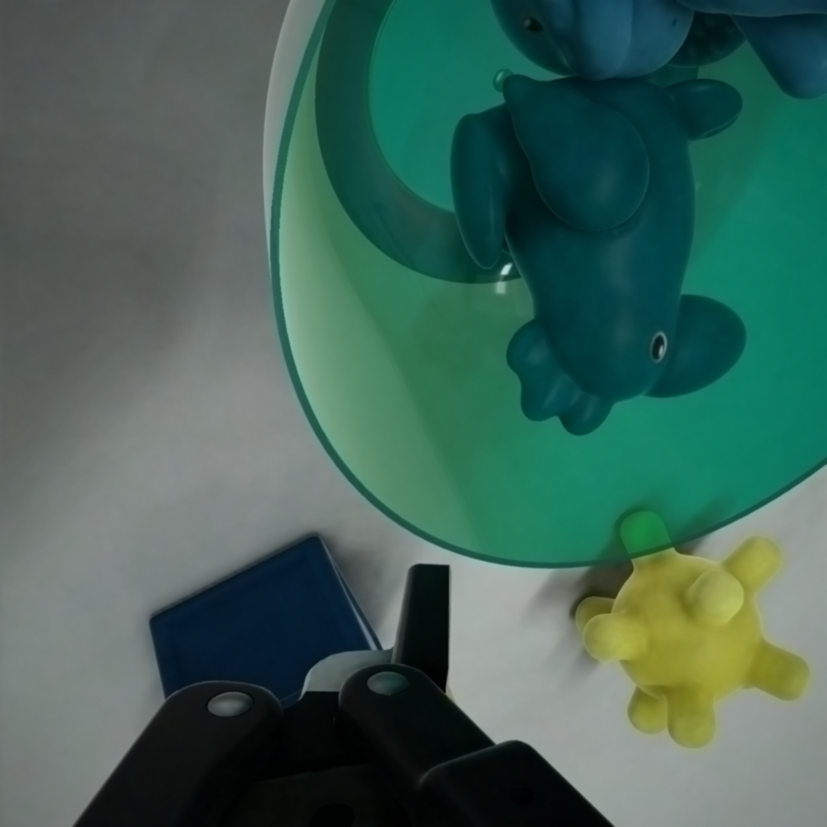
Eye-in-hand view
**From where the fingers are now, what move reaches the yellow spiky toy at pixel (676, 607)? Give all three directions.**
3.8 centimetres to the right / 5.9 centimetres down / 12.3 centimetres forward

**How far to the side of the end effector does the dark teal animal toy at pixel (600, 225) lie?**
0.4 centimetres to the left

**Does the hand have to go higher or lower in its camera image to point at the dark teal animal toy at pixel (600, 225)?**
up

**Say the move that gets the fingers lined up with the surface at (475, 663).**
2.3 centimetres to the left / 9.8 centimetres down

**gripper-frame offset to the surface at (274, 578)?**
8.2 centimetres to the left / 3.9 centimetres down / 9.3 centimetres forward

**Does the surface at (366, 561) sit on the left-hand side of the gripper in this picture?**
yes

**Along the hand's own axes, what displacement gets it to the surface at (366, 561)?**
5.9 centimetres to the left / 4.3 centimetres down / 11.7 centimetres forward

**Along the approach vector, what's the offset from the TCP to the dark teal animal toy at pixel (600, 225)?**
3.9 centimetres

